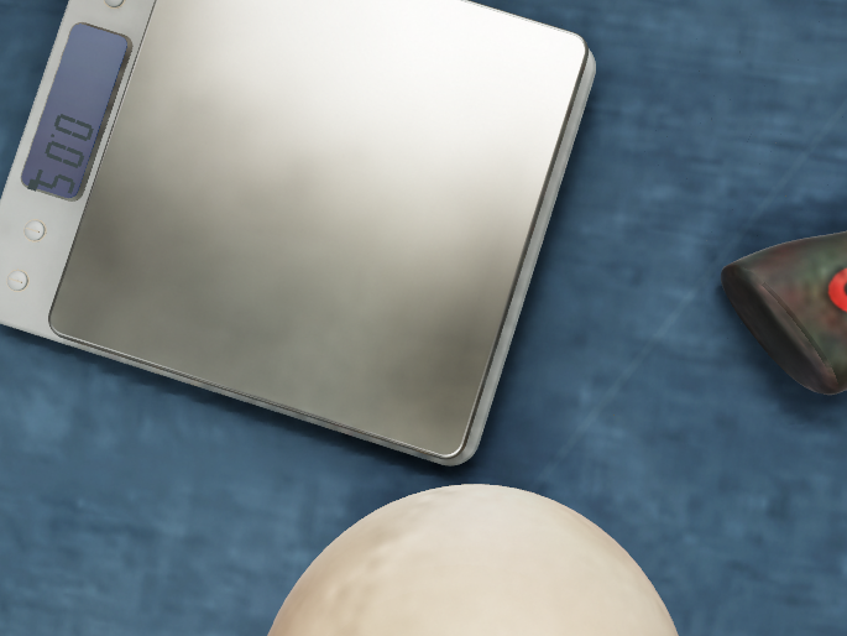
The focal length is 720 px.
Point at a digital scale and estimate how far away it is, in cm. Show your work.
Pixel: (366, 213)
Edge pixels: (34, 97), (537, 258)
Span in pixels = √((537 - 34)² + (258 - 97)²) = 528 px
Physical span ≈ 12.4 cm
Distance = focal length × physical span / span in pixels = 720 × 12.4 / 528 = 16.9 cm
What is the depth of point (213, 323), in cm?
16.0
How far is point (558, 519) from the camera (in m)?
0.101
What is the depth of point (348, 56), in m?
0.162
